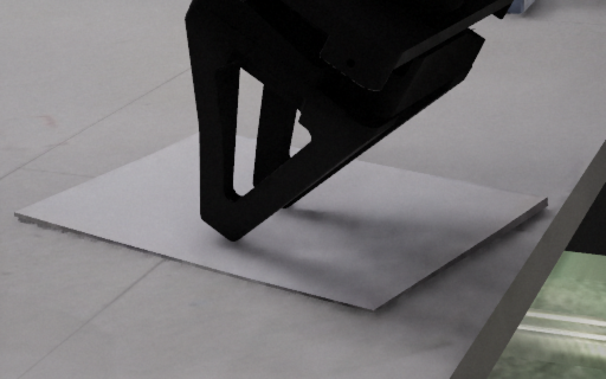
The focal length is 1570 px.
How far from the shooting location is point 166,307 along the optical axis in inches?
18.10

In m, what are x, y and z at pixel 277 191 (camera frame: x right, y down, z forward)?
(-0.008, 0.001, 0.482)

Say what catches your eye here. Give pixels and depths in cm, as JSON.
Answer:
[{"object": "white paper card", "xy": [143, 205], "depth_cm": 53.7}]

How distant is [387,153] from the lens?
597 millimetres

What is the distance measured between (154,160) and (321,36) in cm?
13.7

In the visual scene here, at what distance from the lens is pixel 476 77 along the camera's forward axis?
0.70 m

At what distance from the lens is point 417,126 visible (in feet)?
2.07

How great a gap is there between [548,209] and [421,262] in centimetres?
7.2

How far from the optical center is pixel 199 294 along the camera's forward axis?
1.538ft

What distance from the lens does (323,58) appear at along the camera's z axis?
0.43m

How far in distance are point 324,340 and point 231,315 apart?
0.105 ft

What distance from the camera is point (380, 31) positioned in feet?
1.40

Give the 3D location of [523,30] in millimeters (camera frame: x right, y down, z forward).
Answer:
(110, -79, 785)

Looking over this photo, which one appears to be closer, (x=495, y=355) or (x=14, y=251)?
(x=495, y=355)

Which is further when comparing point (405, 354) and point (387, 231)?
point (387, 231)

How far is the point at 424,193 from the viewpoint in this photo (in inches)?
21.32

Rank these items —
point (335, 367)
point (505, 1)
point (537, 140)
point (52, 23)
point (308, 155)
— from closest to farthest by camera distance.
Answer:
1. point (335, 367)
2. point (308, 155)
3. point (505, 1)
4. point (537, 140)
5. point (52, 23)

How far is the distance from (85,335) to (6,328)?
0.02 meters
